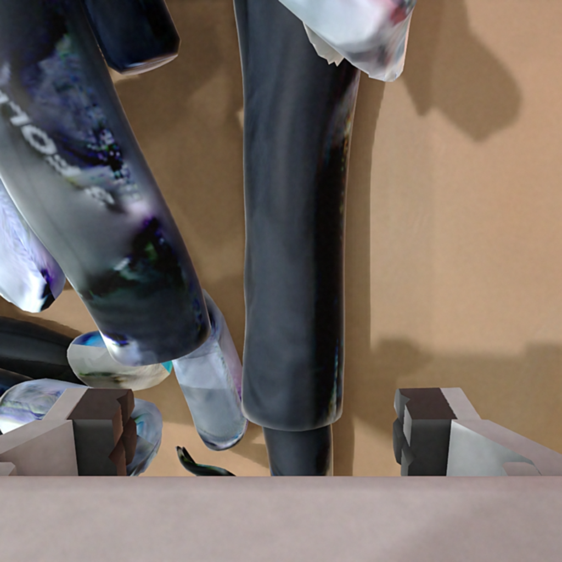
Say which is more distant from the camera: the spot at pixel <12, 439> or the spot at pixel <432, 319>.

spot at pixel <432, 319>

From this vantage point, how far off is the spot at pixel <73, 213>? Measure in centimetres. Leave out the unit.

21.5

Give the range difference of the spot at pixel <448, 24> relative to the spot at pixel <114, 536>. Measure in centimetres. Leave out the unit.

16.1

